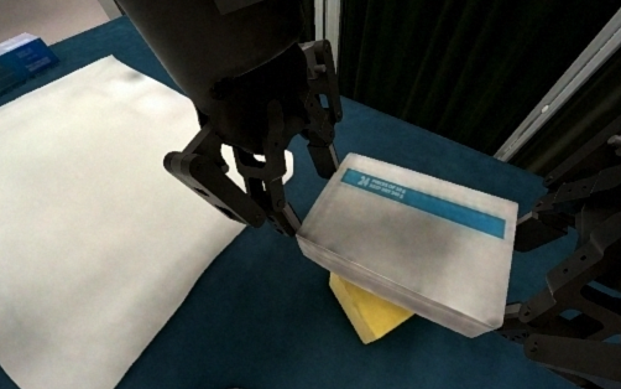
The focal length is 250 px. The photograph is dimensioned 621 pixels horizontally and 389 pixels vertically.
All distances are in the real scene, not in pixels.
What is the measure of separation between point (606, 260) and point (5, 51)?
0.874 meters

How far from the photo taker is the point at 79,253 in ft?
1.012

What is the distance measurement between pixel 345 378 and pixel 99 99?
611mm

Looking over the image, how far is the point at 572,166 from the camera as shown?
145mm

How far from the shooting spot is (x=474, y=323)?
141mm

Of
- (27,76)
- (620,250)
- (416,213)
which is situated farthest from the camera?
(27,76)

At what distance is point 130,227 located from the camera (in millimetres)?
326

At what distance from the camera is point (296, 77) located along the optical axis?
5.68 inches

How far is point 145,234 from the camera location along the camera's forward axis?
1.048ft

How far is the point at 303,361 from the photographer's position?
9.50 inches

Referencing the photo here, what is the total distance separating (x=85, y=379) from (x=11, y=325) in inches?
4.52

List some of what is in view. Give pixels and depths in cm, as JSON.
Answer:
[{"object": "white box", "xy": [452, 238], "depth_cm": 16.6}]

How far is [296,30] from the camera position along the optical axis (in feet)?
0.373

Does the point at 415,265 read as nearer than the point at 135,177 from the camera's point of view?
Yes

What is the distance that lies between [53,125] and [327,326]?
0.562 m

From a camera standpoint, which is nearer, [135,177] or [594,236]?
[594,236]

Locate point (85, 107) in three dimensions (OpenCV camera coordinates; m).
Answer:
(-0.411, -0.160, 0.470)

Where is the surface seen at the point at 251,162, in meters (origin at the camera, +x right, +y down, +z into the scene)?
(-0.038, -0.020, 0.164)
